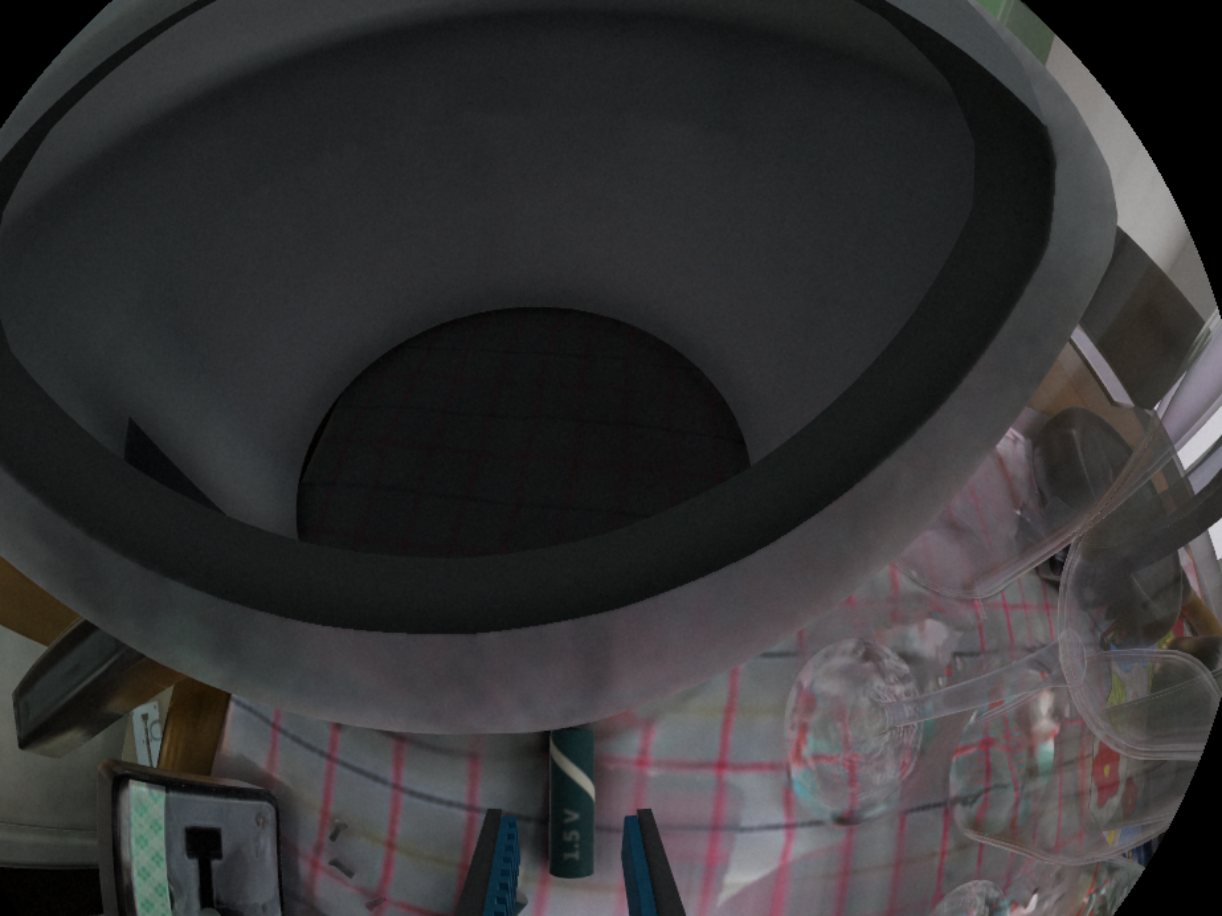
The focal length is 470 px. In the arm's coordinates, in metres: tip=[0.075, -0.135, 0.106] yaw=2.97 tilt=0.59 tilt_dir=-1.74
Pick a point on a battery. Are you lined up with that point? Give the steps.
Battery: at (577, 830)
Going straight down, the gripper lands at: (569, 826)
Offset right in the image ≈ 0.002 m
Offset up in the image ≈ -0.001 m
Image right, in the arm's axes = (cos(yaw), sin(yaw)) = (cos(2.97), sin(2.97)) = (-0.985, 0.171)
Image up, in the arm's axes = (-sin(yaw), cos(yaw)) = (-0.171, -0.985)
Move = offset right × image right + offset up × image up = 0.002 × (-0.985, 0.171) + (-0.001) × (-0.171, -0.985) = (-0.002, 0.001) m
Target = tip + move = (0.075, -0.135) + (-0.002, 0.001) = (0.073, -0.134) m
Length of the move = √((-0.002)² + 0.001²) = 0.002 m
Lined up (within 0.02 m)? 0.002 < 0.02, so yes
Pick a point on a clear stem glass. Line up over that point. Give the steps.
Clear stem glass: at (846, 757)
Going straight down, the gripper lands at: (569, 826)
Offset right in the image ≈ 0.093 m
Offset up in the image ≈ 0.011 m
Image right, in the arm's axes = (cos(yaw), sin(yaw)) = (cos(2.97), sin(2.97)) = (-0.985, 0.171)
Image up, in the arm's axes = (-sin(yaw), cos(yaw)) = (-0.171, -0.985)
Move = offset right × image right + offset up × image up = 0.093 × (-0.985, 0.171) + 0.011 × (-0.171, -0.985) = (-0.093, 0.005) m
Target = tip + move = (0.075, -0.135) + (-0.093, 0.005) = (-0.018, -0.130) m
Length of the move = √((-0.093)² + 0.005²) = 0.093 m
Lined up already (within 0.02 m)? 0.093 ≥ 0.02, so no
